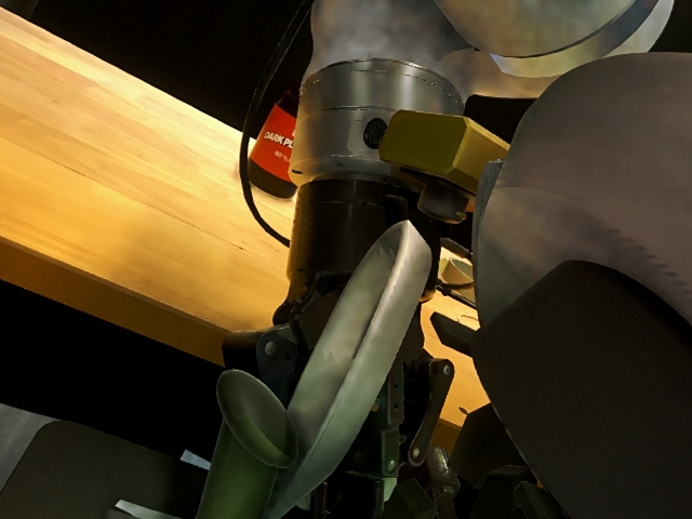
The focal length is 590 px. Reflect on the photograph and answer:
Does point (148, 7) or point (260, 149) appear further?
point (148, 7)

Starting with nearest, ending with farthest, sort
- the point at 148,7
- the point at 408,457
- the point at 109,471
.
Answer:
the point at 109,471
the point at 408,457
the point at 148,7

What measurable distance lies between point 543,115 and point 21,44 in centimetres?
73.6

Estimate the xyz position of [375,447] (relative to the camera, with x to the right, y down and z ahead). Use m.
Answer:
(0.015, 0.092, 0.292)

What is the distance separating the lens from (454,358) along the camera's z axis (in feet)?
1.820

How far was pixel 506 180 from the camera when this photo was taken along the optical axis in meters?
0.172

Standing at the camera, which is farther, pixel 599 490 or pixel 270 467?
pixel 270 467

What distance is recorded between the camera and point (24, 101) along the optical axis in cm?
55.3

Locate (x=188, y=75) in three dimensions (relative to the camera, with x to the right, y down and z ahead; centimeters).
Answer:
(-29.7, -34.9, 112.2)

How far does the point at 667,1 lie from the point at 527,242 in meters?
0.164

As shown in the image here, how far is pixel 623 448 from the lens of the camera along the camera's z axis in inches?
4.27

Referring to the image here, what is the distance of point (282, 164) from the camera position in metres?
0.684

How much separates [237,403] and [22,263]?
0.785 ft

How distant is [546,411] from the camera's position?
4.84 inches

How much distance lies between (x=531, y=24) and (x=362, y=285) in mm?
125

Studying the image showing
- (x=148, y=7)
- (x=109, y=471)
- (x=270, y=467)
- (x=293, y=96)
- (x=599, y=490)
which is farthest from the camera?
(x=148, y=7)

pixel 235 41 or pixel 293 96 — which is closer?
pixel 293 96

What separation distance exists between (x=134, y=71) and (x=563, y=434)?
45.18 inches

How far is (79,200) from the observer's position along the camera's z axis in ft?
1.429

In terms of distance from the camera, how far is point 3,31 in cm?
71.8

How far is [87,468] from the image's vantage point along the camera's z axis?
10.20 inches

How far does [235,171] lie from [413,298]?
566 millimetres

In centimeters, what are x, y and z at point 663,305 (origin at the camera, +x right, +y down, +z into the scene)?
(6.7, 1.0, 12.4)
